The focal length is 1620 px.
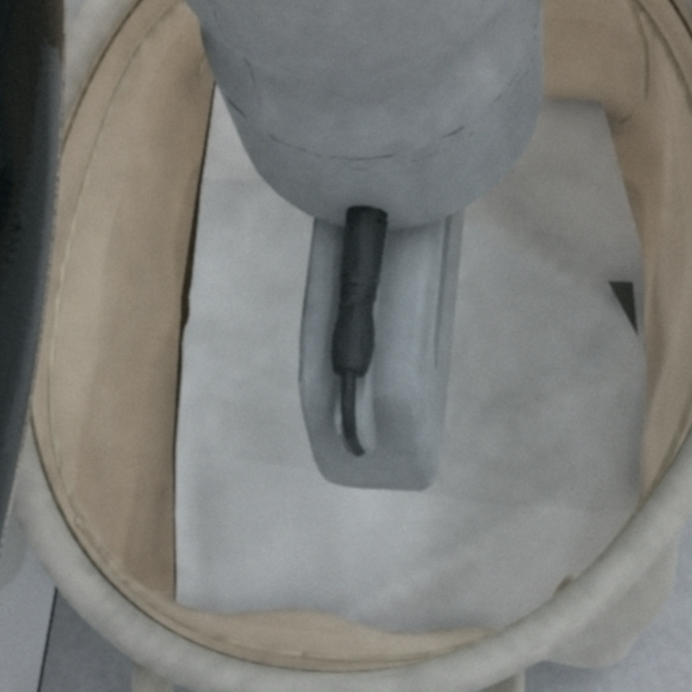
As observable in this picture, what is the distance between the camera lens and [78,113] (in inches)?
23.36

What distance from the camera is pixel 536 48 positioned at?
0.42 m

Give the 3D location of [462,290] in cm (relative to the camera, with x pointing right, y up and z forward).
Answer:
(5.0, 2.4, 69.2)

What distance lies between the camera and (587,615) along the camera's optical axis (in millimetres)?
503

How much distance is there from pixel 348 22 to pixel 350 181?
0.08 metres

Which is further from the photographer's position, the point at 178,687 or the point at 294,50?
the point at 178,687

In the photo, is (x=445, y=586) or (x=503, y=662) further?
(x=445, y=586)

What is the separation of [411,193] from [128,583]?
20.2 cm

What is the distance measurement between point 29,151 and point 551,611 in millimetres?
213

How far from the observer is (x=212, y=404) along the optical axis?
2.118 ft

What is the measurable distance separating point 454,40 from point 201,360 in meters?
0.30

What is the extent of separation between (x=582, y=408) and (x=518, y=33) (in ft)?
0.94

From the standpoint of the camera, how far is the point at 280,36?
0.35 m

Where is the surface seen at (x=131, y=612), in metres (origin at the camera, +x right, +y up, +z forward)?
(-0.069, -0.086, 0.519)

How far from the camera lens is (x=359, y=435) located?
1.411ft

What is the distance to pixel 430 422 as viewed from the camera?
459 mm

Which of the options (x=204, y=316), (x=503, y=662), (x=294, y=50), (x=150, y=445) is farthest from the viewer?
(x=150, y=445)

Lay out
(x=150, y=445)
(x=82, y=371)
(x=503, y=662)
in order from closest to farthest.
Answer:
(x=503, y=662)
(x=82, y=371)
(x=150, y=445)

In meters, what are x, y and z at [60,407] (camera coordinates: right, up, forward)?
(-0.106, -0.023, 0.595)

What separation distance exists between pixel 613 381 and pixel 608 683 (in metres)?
0.14

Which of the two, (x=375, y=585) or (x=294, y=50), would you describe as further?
(x=375, y=585)

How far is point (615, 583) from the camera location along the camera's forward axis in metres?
0.50

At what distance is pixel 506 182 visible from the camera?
0.70 metres
